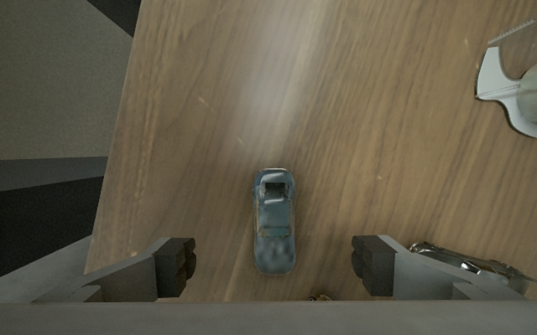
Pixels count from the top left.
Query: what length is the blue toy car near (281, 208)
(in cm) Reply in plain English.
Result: At full length, the blue toy car near (281, 208) measures close to 7.2 cm.
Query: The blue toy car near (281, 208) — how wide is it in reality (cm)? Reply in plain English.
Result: The blue toy car near (281, 208) is roughly 2.6 cm across.
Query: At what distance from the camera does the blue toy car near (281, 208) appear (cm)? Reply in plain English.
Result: Relative to the camera, the blue toy car near (281, 208) sits at a depth of 11.0 cm.
